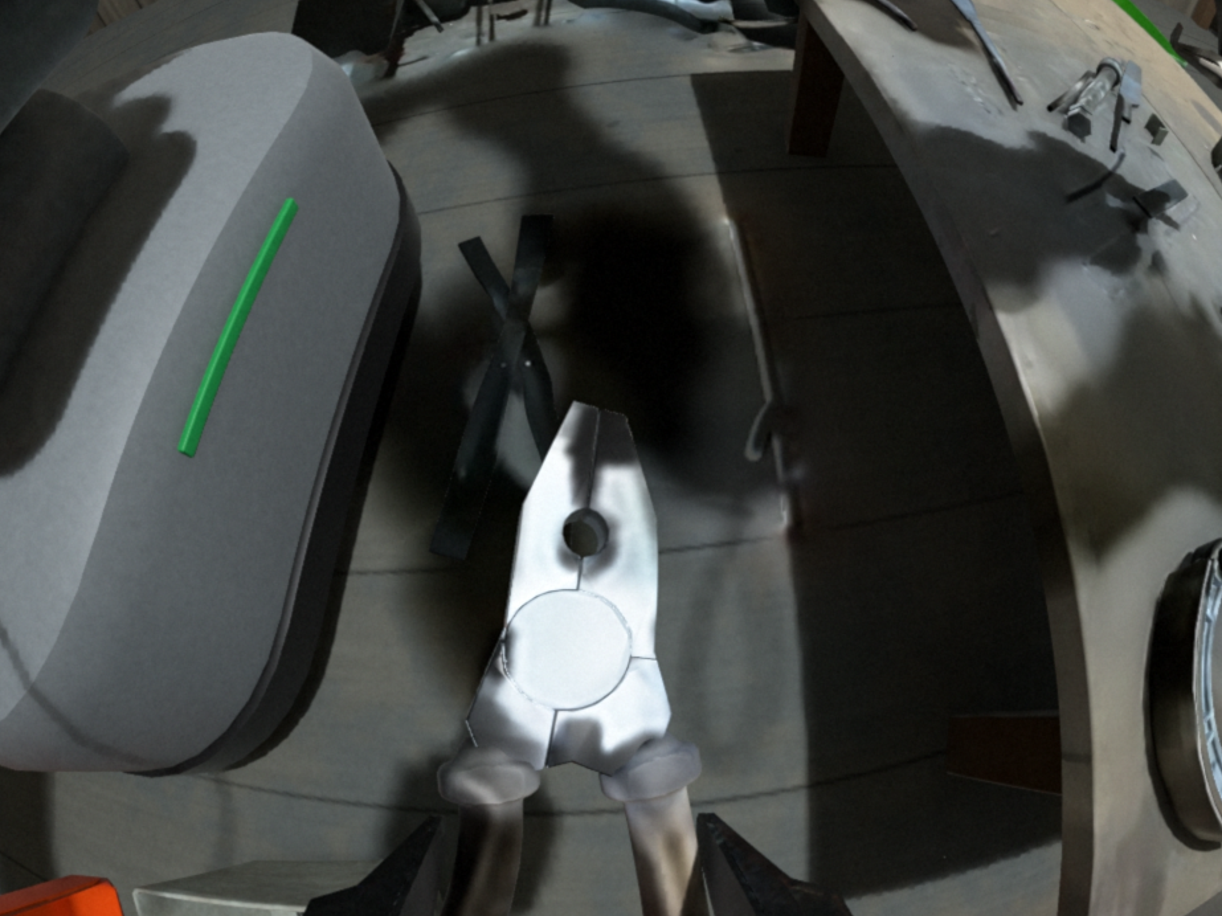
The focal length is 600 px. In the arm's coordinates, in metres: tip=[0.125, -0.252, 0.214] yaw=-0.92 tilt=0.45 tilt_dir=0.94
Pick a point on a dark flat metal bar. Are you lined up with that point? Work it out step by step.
Dark flat metal bar: at (539, 413)
Where the gripper would land: (625, 721)
Error right in the picture ≈ -0.059 m
Error up in the picture ≈ 0.230 m
Picture right, in the arm's axes = (cos(yaw), sin(yaw)) = (cos(-0.92), sin(-0.92)) = (0.606, -0.796)
Picture up, in the arm's axes = (-sin(yaw), cos(yaw)) = (0.796, 0.606)
Move = error right × picture right + error up × picture up = -0.059 × (0.606, -0.796) + 0.230 × (0.796, 0.606) = (0.147, 0.186) m
Goal = tip + move = (0.125, -0.252) + (0.147, 0.186) = (0.272, -0.066) m
Distance to move = √(0.147² + 0.186²) = 0.237 m
Lined up (within 0.02 m)? 0.237 ≥ 0.02, so no
